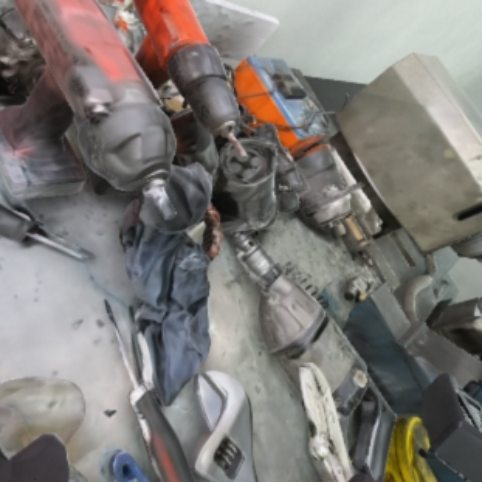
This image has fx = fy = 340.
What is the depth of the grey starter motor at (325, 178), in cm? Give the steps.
True size ≈ 12.2 cm
Endpoints: (310, 219), (334, 156)
Size in the image = sqrt((334 - 310)^2 + (219 - 156)^2) = 67 px
Distance from the camera = focal length * true size / size in the image = 340 * 12.2 / 67 = 61.9 cm
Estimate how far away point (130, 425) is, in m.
0.335
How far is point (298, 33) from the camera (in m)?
0.857
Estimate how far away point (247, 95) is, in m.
0.650
